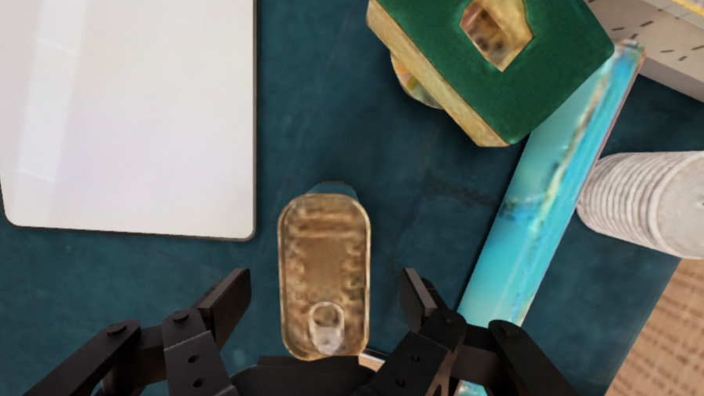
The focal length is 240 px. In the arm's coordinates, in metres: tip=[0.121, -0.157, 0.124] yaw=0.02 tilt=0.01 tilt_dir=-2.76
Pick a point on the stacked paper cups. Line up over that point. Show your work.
Stacked paper cups: at (649, 192)
Where the gripper would land: (333, 235)
Gap right in the picture ≈ 0.215 m
Gap up in the picture ≈ 0.047 m
Picture right, in the arm's axes = (cos(yaw), sin(yaw)) = (cos(0.02), sin(0.02)) = (1.000, 0.020)
Picture up, in the arm's axes = (-sin(yaw), cos(yaw)) = (-0.020, 1.000)
Move = gap right * picture right + gap up * picture up = 0.215 * (1.000, 0.020) + 0.047 * (-0.020, 1.000) = (0.214, 0.051) m
Target = tip + move = (0.121, -0.157) + (0.214, 0.051) = (0.335, -0.106) m
Distance to move = sqrt(0.214^2 + 0.051^2) = 0.220 m
Lined up already (within 0.02 m)? 0.220 >= 0.02, so no
